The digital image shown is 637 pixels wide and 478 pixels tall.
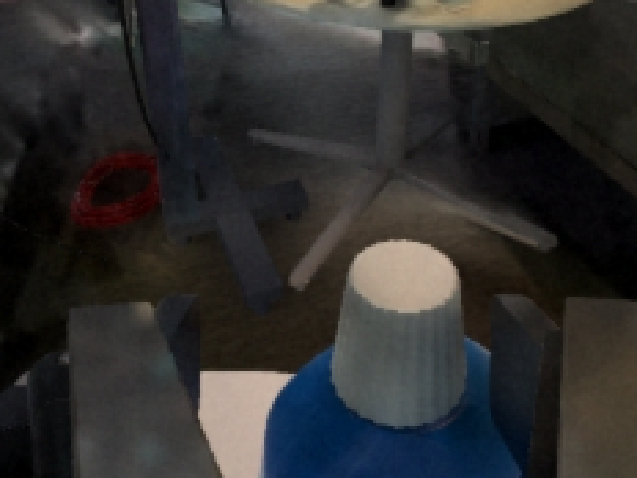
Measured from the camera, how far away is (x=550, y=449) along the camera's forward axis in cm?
7.0

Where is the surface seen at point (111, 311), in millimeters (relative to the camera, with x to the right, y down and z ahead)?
(-24, 8, 97)

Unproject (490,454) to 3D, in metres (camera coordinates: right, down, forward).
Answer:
(0.030, 0.037, 0.152)

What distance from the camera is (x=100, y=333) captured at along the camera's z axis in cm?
8.9

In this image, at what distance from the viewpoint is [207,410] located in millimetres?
847

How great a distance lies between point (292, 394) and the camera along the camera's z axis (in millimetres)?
166

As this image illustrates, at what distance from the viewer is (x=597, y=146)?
1.901 meters

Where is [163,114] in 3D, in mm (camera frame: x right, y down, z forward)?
(-352, -288, 1871)

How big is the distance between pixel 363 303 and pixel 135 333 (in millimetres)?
57

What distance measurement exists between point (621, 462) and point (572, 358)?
2.2cm

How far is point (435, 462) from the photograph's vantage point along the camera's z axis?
0.490 ft

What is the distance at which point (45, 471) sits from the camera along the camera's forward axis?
6.8 centimetres

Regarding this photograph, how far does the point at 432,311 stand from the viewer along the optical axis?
13.7 cm

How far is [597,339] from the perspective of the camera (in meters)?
0.089
